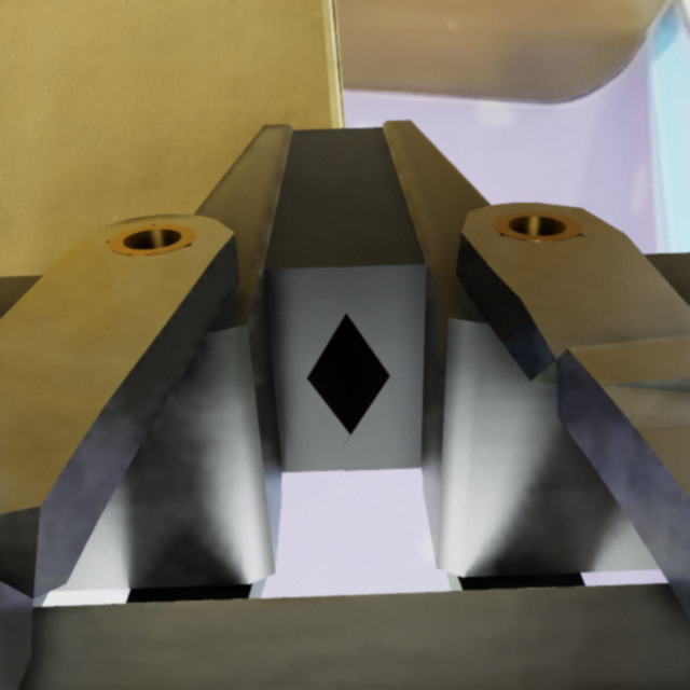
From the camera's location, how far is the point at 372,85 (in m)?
0.463

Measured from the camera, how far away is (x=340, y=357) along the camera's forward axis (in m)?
0.076

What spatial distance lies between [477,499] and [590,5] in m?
0.445

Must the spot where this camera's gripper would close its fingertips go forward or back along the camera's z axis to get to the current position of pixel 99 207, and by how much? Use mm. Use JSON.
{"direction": "forward", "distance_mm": 117}

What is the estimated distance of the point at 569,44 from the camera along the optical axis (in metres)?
0.443

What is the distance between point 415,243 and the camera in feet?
0.202

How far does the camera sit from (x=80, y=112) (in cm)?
24.5

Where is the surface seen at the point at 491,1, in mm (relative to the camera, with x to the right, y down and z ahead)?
(86, -203, 410)

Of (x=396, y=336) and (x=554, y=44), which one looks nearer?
(x=396, y=336)

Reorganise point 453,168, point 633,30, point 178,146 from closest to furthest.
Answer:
point 453,168 → point 178,146 → point 633,30

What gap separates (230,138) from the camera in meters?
0.218

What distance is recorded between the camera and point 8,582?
0.024 meters

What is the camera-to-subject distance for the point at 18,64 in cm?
26.7

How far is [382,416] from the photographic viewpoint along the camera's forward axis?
6.5 cm

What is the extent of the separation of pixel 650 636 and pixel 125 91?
0.833 feet

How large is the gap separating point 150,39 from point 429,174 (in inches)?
8.23

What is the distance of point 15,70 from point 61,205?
76 mm

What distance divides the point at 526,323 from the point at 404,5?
421mm

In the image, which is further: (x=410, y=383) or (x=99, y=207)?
(x=99, y=207)

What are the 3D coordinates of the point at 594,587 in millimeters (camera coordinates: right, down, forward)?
(10, 9, 27)

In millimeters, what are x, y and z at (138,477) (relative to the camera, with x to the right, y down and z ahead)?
(-15, 10, 52)

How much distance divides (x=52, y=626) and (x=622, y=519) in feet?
0.143

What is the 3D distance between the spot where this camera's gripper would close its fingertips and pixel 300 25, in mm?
147

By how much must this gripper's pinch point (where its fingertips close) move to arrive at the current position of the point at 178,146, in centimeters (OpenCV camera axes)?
(-5.3, -4.2, 11.6)

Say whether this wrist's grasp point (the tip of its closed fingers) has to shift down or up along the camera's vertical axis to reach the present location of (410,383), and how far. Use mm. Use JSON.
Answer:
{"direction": "down", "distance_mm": 26}

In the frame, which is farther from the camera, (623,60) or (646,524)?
(623,60)

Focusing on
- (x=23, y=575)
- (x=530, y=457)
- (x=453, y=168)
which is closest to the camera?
(x=23, y=575)
